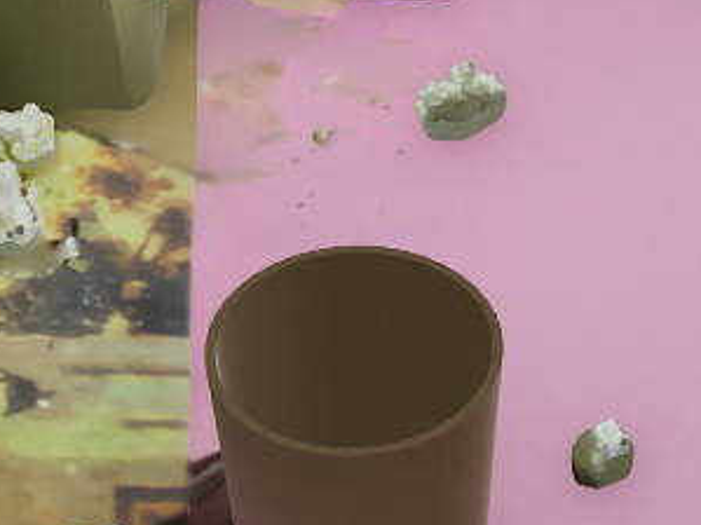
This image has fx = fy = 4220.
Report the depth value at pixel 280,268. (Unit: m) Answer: 1.21
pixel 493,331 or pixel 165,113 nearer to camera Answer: pixel 493,331
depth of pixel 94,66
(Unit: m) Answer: 1.37
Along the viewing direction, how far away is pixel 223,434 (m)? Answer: 1.18
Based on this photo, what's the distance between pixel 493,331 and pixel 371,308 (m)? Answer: 0.05
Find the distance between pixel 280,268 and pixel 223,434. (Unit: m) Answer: 0.06
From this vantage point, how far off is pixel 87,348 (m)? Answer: 1.30
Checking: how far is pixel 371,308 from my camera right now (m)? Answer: 1.22
